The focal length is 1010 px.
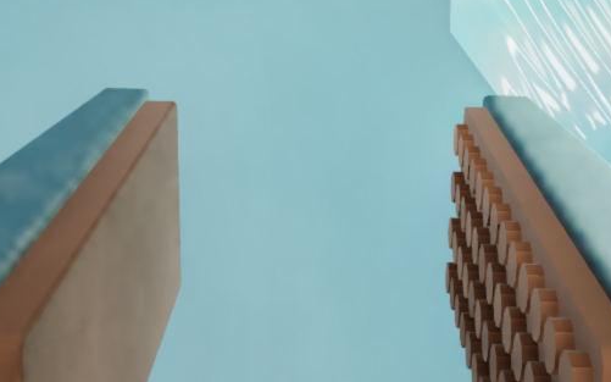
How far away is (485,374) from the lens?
82 mm

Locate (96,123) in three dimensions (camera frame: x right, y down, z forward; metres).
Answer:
(-0.018, -0.006, 0.086)

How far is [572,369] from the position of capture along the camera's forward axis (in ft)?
0.17

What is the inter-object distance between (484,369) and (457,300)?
1.3 cm

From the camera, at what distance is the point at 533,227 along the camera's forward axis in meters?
0.07

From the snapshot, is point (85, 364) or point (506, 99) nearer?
point (85, 364)

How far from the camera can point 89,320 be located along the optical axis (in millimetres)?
64

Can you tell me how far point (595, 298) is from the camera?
0.06 meters

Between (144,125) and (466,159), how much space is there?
0.03 meters

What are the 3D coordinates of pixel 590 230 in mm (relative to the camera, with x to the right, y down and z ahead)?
(18, 2, 63)

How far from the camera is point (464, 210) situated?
3.58 inches

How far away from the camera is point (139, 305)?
82 mm

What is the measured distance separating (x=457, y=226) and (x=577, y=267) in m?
0.04

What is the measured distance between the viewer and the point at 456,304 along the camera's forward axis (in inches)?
3.72

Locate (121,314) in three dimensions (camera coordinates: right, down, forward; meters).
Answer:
(-0.013, 0.009, 0.074)

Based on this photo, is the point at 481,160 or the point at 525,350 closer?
the point at 525,350

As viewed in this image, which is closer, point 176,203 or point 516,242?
point 516,242

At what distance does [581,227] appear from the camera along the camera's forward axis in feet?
0.21
